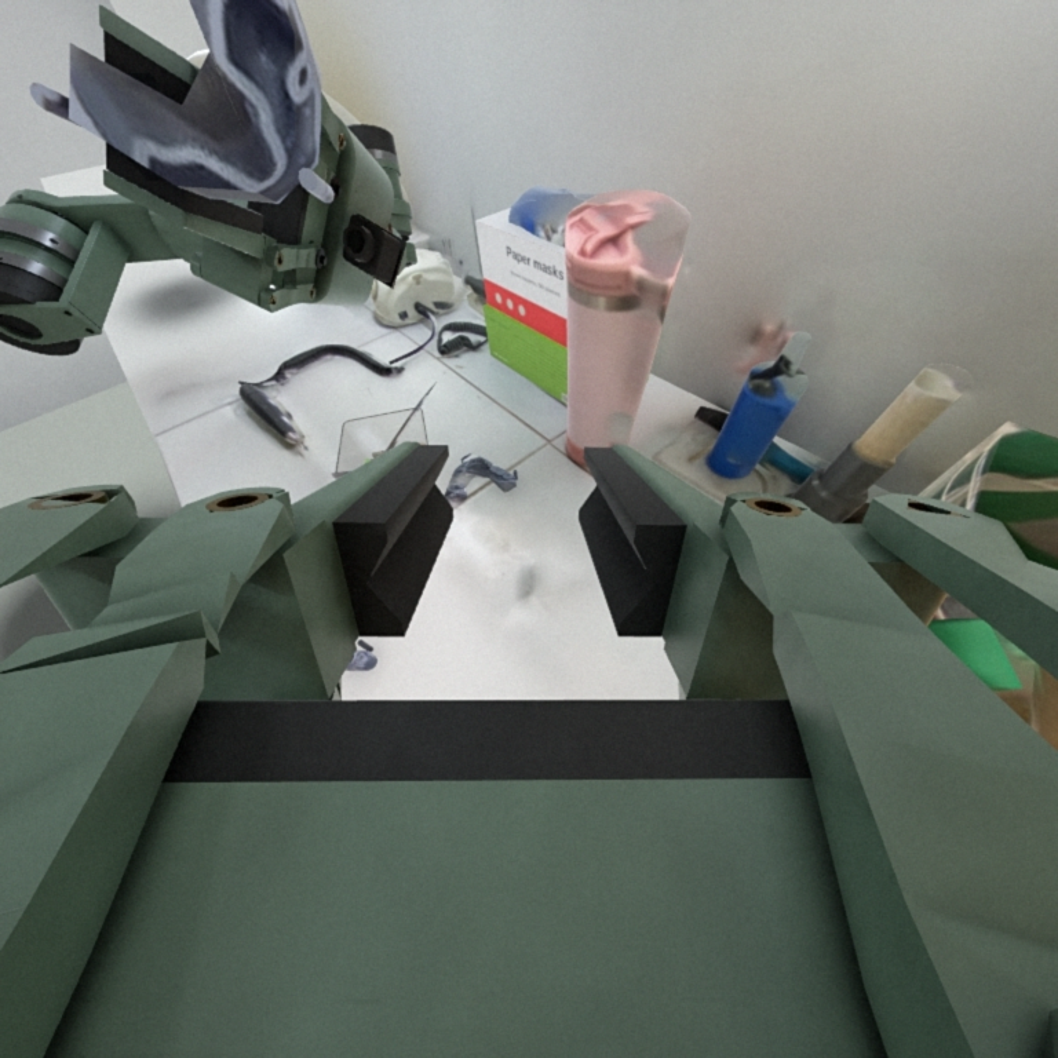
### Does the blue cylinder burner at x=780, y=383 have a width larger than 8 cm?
No.

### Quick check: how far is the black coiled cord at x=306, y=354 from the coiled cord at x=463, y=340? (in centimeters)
26.0 cm.

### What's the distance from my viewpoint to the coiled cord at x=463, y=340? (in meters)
0.570 m.

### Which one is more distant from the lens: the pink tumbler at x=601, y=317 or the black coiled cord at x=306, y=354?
The black coiled cord.

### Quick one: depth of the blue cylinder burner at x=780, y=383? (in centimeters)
32.1 cm.

